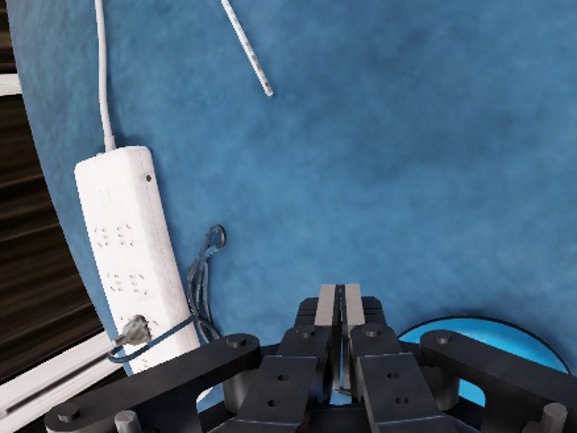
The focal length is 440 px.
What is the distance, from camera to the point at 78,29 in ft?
1.24

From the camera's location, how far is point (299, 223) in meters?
0.29

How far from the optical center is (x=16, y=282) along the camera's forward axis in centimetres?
57.4

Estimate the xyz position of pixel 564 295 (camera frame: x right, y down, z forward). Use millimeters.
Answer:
(149, 45, 204)

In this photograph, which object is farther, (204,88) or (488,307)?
(204,88)

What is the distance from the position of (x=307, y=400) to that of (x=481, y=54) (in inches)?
7.67

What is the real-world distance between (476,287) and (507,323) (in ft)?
0.09

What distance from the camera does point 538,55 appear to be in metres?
0.18

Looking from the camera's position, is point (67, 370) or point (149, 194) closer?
point (149, 194)

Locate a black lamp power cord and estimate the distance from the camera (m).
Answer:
[195,300], 0.350 m

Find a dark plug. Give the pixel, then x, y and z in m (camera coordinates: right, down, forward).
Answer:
(136, 327), at (-0.132, 0.094, 0.355)

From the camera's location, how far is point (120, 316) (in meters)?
0.39

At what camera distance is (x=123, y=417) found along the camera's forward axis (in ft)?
0.26

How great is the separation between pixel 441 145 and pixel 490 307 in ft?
0.32

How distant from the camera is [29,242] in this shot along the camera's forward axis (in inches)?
24.31

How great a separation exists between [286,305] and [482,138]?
177 millimetres

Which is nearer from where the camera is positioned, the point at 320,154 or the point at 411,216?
the point at 411,216

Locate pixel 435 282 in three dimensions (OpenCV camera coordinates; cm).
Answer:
(8.5, 3.9, 24.5)

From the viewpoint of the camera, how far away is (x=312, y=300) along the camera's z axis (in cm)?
15.1
